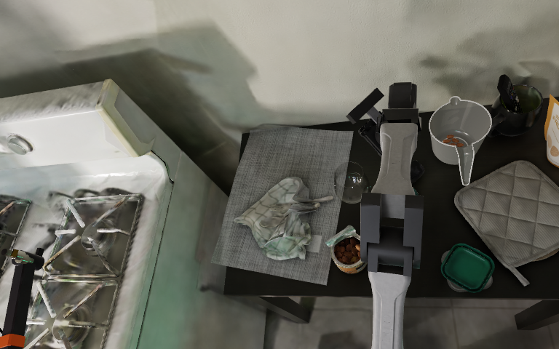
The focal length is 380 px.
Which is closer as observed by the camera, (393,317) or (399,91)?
(393,317)

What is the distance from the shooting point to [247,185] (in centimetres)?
110.9

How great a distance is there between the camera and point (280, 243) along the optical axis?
3.255 ft

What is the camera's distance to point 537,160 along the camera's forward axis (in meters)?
0.91

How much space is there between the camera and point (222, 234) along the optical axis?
1.06 metres

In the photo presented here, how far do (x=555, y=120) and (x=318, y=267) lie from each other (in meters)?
0.62

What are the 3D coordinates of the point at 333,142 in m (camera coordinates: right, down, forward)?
(0.157, -0.094, 1.093)

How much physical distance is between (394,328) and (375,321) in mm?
30

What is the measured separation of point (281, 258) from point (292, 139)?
36.3 cm

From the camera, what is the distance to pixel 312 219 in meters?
1.00

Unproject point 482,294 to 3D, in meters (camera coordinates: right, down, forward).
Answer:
(0.440, 0.260, 0.814)

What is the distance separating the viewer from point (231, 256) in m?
1.02

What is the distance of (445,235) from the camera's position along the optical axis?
891mm

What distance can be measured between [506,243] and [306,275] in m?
0.46

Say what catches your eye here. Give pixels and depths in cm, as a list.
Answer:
- green lid (477, 266): 80.7 cm
- clear stemless glass (351, 191): 91.2 cm
- clear plastic jug (472, 128): 95.2 cm
- checked cloth (278, 245): 99.3 cm
- grey quilted pot holder (507, 214): 85.5 cm

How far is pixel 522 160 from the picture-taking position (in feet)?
2.98

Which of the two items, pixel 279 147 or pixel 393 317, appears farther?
pixel 279 147

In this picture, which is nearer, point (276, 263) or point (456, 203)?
point (456, 203)
